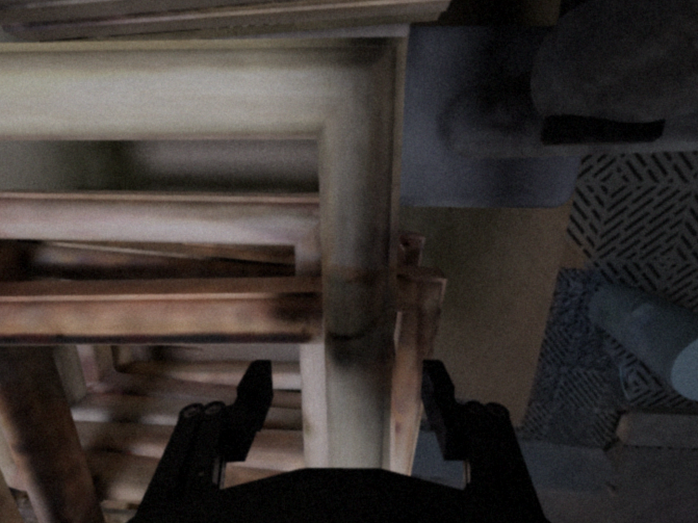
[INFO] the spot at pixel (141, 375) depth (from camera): 500 millimeters.
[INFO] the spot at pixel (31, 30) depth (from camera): 325 millimeters.
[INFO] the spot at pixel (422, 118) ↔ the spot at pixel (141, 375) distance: 855 millimeters.
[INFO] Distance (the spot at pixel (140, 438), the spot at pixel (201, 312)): 346 millimeters.
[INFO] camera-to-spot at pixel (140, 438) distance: 409 millimeters.
